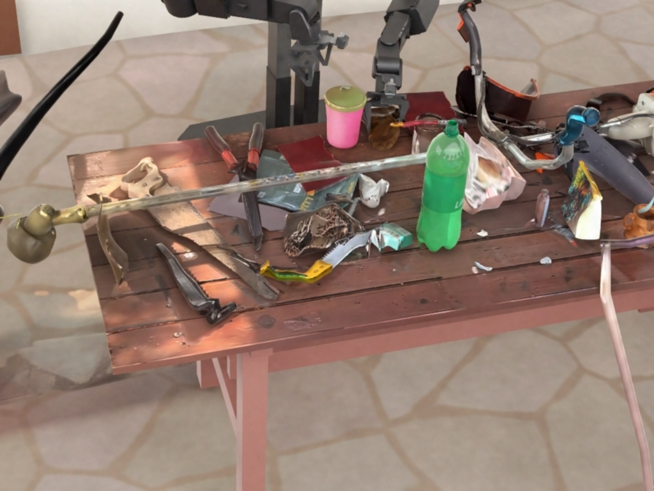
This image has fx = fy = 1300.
Operator: At what distance from the camera does the rusty hand saw @ (205, 234) appear, in cm?
Robot: The rusty hand saw @ (205, 234) appears at a camera distance of 304 cm.
Operator: What's the distance from my viewpoint to the green soda bottle @ (451, 157), in cm?
Robot: The green soda bottle @ (451, 157) has a depth from the camera of 287 cm.
Operator: Please tell me the depth of pixel (1, 307) as seen from the camera. I need it in cm.
Robot: From the lens, pixel (1, 307) is about 402 cm away.
Operator: How far off is pixel (523, 70) from whoever took this picture, in cm?
Robot: By my estimate, pixel (523, 70) is 512 cm from the camera.
Operator: How far is the grass trimmer @ (40, 232) from the green soda bottle @ (451, 157), in cm?
Robot: The Euclidean distance from the grass trimmer @ (40, 232) to the green soda bottle @ (451, 157) measures 92 cm.
Operator: Give an estimate of the distance between the pouch @ (584, 223) and the rusty hand saw @ (205, 234). I need it in cm.
Robot: As the crow flies, the pouch @ (584, 223) to the rusty hand saw @ (205, 234) is 89 cm.
